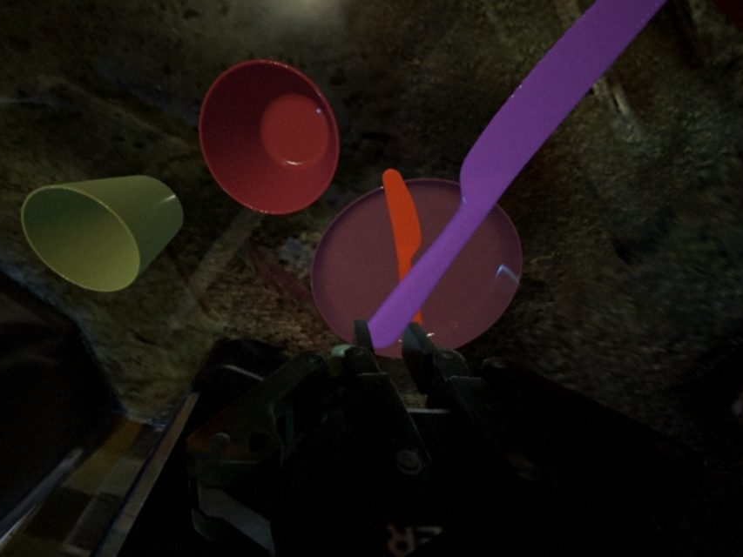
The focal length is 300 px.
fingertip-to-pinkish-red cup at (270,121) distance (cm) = 18
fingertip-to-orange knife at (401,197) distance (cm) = 12
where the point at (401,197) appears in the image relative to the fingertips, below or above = above
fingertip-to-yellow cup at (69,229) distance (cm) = 24
